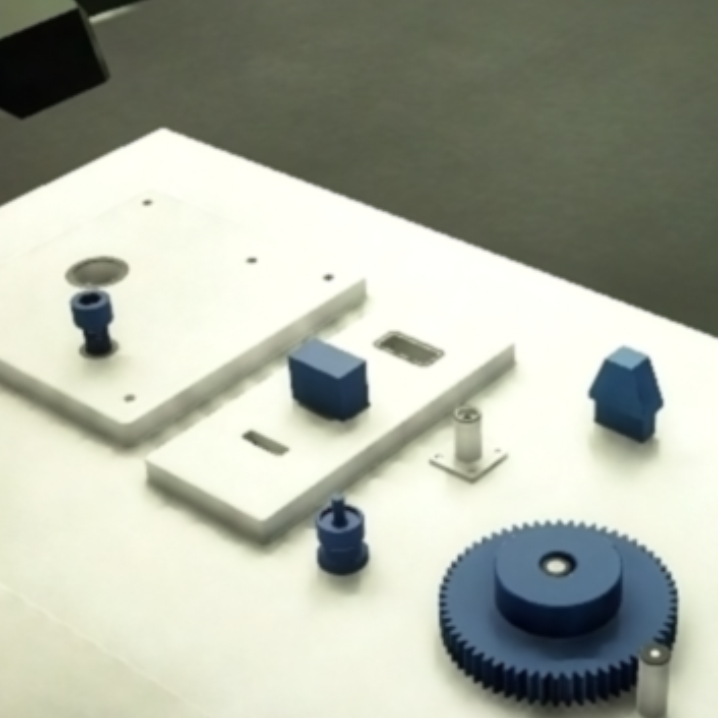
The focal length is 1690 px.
Query: The small blue bolt near (98, 320) or the small blue stepped cylinder near (336, 552), which one's closer?
Result: small blue stepped cylinder
Query: Quick check: width of the small blue block near (633, 387), in cm? Just the number.
Result: 2.2
Query: Estimate the camera's range to the small blue block near (633, 387). [cm] Just the number.
Result: 49.7
